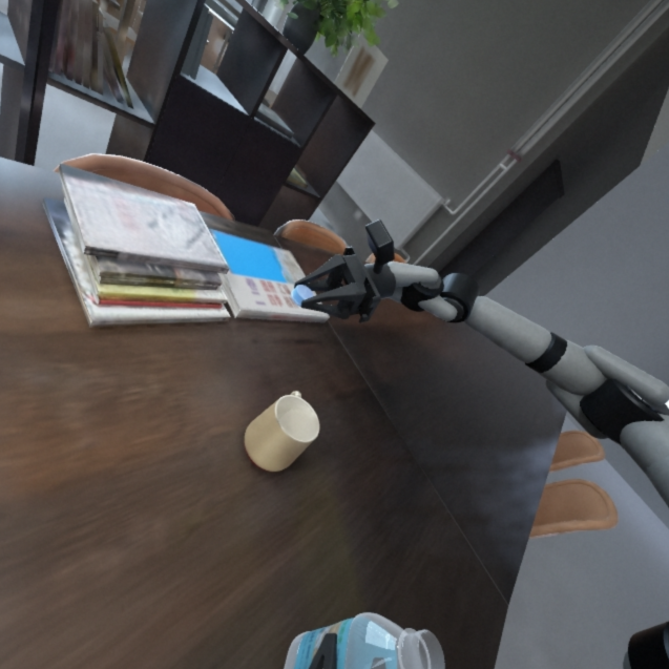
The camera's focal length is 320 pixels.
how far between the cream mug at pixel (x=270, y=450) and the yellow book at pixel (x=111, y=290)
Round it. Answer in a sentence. The yellow book at pixel (x=111, y=290) lies at a distance from the cream mug at pixel (x=270, y=450) of about 35 cm.
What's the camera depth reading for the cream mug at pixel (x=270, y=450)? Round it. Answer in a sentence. In camera coordinates, the cream mug at pixel (x=270, y=450) has a depth of 47 cm.
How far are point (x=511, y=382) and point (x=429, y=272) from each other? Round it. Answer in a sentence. The segment joining point (x=511, y=382) and point (x=429, y=272) has a length of 153 cm.
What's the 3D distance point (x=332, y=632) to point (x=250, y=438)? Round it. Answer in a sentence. The real-world distance between point (x=332, y=632) and point (x=250, y=438) is approximately 26 cm.
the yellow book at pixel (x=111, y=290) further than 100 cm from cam no
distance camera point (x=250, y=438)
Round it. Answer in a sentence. The camera sees point (x=250, y=438) at a depth of 49 cm.
